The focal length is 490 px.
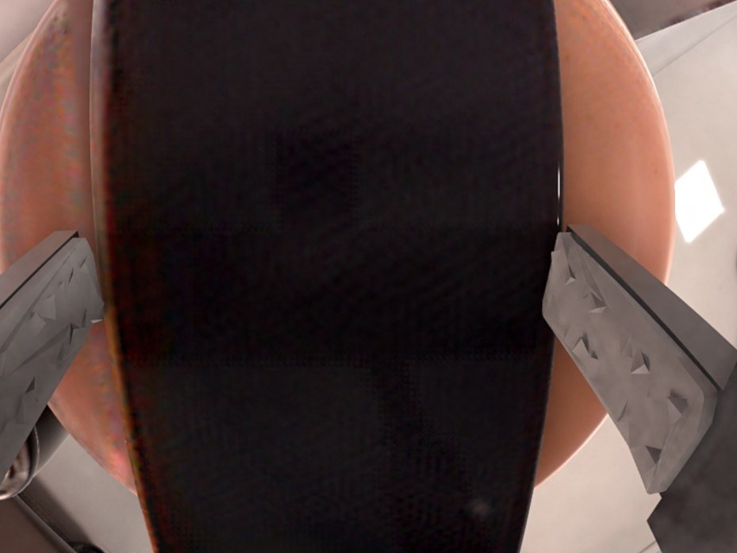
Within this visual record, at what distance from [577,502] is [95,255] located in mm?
390

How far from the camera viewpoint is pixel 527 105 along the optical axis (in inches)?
2.83

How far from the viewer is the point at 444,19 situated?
6.8cm

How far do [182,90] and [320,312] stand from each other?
0.131ft

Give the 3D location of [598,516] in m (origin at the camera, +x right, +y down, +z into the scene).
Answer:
(0.197, 0.202, 0.354)

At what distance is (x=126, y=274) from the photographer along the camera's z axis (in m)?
0.072

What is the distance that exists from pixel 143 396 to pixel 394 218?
0.051 meters

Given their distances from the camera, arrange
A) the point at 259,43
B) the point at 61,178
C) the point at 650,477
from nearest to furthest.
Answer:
1. the point at 650,477
2. the point at 259,43
3. the point at 61,178

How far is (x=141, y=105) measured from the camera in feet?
0.218

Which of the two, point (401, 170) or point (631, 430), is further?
point (401, 170)

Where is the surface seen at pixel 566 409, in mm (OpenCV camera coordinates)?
(47, 32, 108)

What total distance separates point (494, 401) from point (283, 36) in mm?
68

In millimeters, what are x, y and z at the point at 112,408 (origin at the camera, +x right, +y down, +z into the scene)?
(-57, 30, 98)

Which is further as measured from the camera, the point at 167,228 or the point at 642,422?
the point at 167,228

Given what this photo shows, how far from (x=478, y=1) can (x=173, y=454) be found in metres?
0.091

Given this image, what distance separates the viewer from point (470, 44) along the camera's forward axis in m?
0.069

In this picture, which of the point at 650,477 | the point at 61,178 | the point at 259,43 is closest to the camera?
the point at 650,477

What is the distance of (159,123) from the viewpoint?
0.067 m

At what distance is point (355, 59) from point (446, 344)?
4.6 centimetres

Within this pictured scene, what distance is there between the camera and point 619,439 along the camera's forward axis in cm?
34.0

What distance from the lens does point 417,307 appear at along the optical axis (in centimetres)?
7.7

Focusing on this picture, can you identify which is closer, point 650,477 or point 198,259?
point 650,477

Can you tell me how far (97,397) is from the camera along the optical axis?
98 mm
